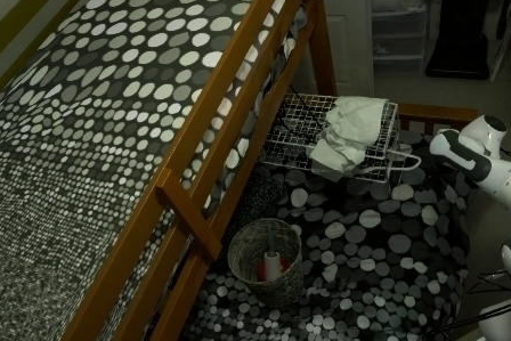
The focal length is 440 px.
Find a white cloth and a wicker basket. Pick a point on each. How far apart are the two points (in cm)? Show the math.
White cloth: pixel (346, 132), depth ~ 162.1 cm
Wicker basket: pixel (268, 295), depth ~ 161.5 cm
Offset in the image plane ~ 66.7 cm
Depth offset = 162.1 - 161.5 = 0.6 cm
Distance = sqrt(offset in the image plane**2 + depth offset**2) = sqrt(66.7**2 + 0.6**2) = 66.7 cm
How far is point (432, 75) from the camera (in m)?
3.092
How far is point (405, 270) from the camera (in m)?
1.651
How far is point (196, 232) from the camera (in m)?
1.068
